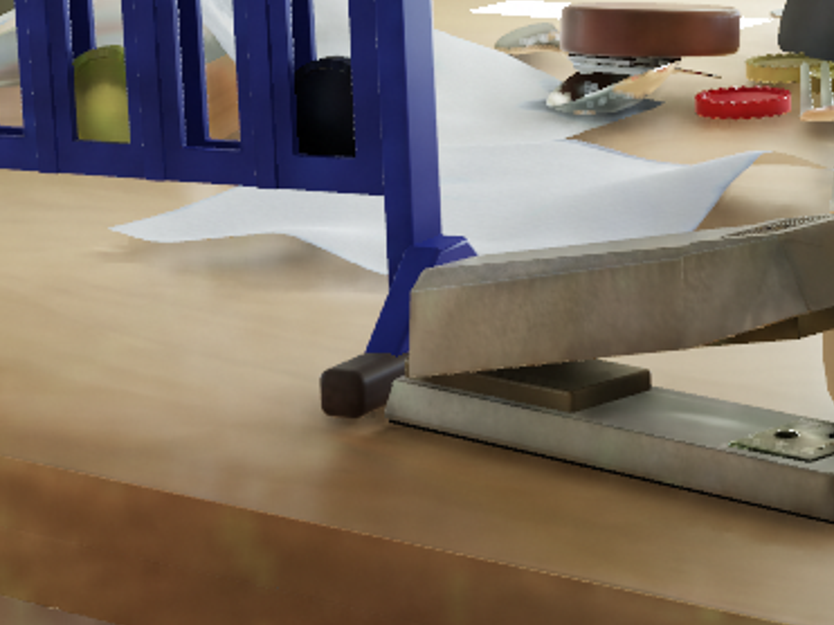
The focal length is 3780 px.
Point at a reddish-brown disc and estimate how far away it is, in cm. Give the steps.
Pixel: (637, 39)
Endpoints: (559, 38), (739, 38)
Size in pixels = 739 - 559 = 180 px
Actual size: about 6.3 cm
Distance from the camera = focal length * actual size / size in pixels = 3780 * 6.3 / 180 = 132.3 cm
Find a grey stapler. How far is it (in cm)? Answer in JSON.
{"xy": [524, 374], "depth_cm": 88.0}
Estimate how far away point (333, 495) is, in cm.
84.9
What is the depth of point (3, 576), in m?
0.909
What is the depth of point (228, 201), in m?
1.150
